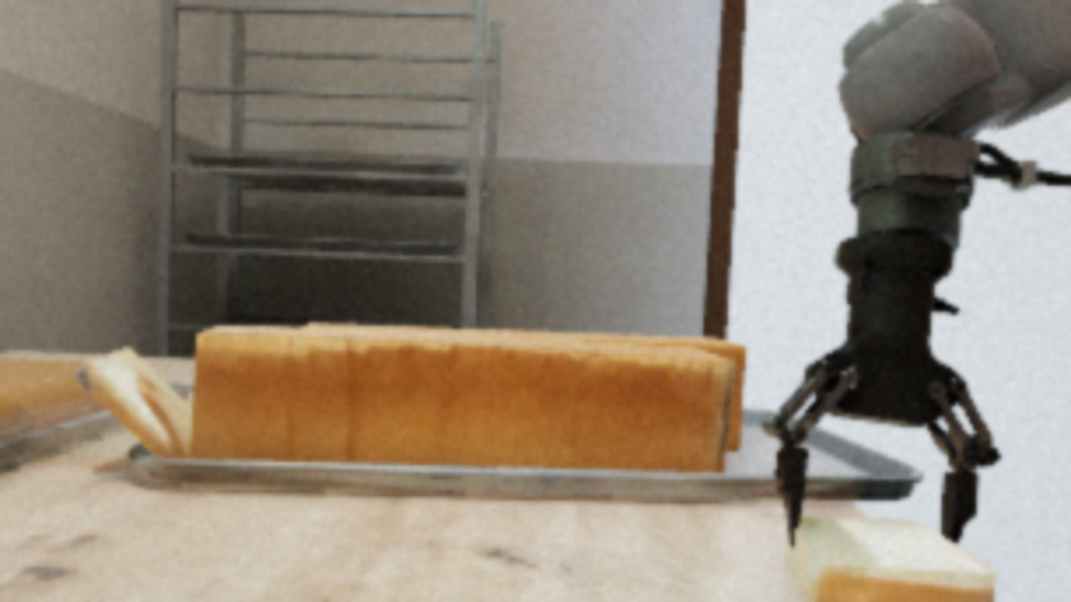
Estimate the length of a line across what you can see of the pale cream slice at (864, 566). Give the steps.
Real size ≈ 11.1 cm
Opposite edges: (788, 563), (997, 572)
Apparent size = sqrt((997 - 788)^2 + (572 - 563)^2) = 209 px
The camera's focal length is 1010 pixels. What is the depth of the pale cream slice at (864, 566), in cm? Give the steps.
Depth = focal length * real size / apparent size = 1010 * 11.1 / 209 = 53.6 cm
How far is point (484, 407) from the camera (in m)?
0.791
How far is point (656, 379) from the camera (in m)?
0.808
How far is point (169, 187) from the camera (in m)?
2.179
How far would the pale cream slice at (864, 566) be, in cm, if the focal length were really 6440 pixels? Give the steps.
Depth = focal length * real size / apparent size = 6440 * 11.1 / 209 = 342.0 cm
